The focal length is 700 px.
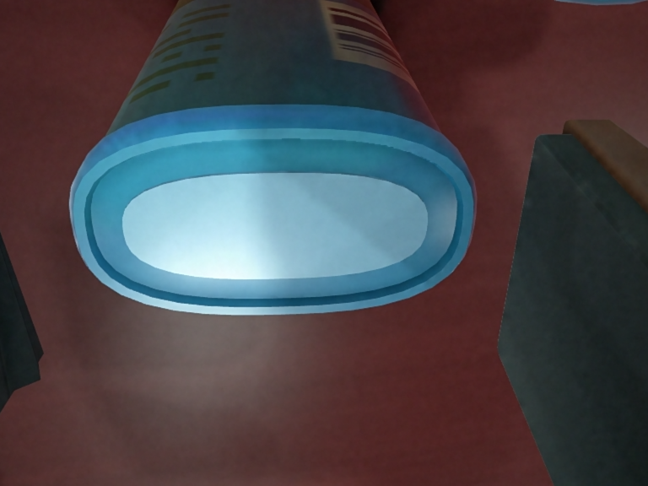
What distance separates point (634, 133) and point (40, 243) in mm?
133

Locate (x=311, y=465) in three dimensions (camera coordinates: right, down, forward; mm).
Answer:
(-3, 63, 198)

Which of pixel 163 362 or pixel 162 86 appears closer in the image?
pixel 162 86

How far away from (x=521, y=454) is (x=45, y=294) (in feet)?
0.449

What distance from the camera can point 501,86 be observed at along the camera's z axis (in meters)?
0.144

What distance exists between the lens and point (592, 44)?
0.462ft

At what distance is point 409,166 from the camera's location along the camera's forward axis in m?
0.067

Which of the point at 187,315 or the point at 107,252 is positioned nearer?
the point at 107,252

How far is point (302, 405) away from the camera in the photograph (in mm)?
186

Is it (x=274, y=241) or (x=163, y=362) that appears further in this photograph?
(x=163, y=362)

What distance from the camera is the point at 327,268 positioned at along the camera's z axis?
7.2cm

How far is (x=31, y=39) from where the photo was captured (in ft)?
0.438

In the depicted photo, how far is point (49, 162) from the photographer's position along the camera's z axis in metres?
0.147

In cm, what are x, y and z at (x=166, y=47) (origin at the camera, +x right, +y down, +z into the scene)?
(-2.1, -2.6, 9.4)

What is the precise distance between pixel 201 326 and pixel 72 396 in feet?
0.133

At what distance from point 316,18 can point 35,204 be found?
83 millimetres

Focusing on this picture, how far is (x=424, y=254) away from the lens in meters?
0.072
